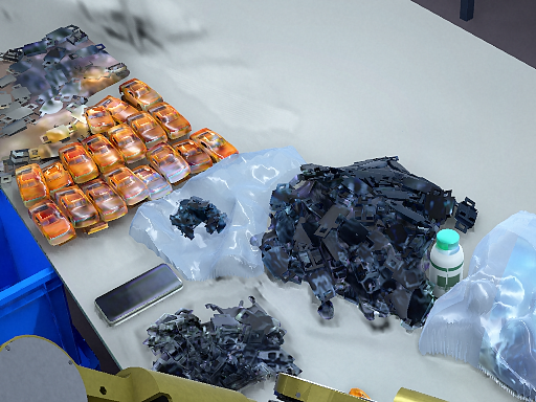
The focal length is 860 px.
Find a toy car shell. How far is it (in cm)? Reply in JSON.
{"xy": [162, 150], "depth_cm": 189.9}
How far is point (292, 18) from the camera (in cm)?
239.1
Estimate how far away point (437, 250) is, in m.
1.49
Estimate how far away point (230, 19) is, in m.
2.42
